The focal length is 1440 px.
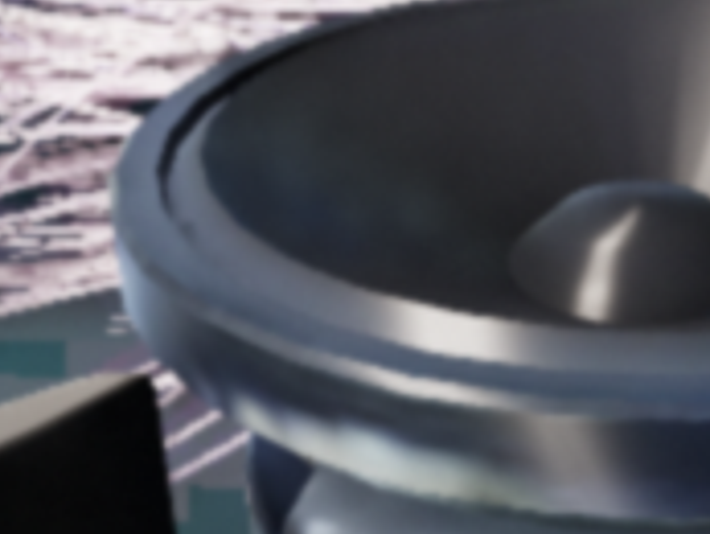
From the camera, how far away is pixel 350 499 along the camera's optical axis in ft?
0.226

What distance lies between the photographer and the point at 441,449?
0.059m

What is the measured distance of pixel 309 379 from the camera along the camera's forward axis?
61mm

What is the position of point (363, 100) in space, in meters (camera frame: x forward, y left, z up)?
(0.094, -0.001, 0.011)

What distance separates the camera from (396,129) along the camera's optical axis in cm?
9.3

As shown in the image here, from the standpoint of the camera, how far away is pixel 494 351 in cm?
6.1

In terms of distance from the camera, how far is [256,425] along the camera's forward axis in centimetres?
6.5

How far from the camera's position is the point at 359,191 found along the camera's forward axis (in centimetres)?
8.6

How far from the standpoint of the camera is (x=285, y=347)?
62 mm

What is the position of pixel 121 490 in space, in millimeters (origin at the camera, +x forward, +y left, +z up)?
(75, 12, -11)

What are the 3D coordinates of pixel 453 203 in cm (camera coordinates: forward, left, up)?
(8.9, -0.6, 0.4)

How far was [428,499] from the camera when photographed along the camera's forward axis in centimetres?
6.8
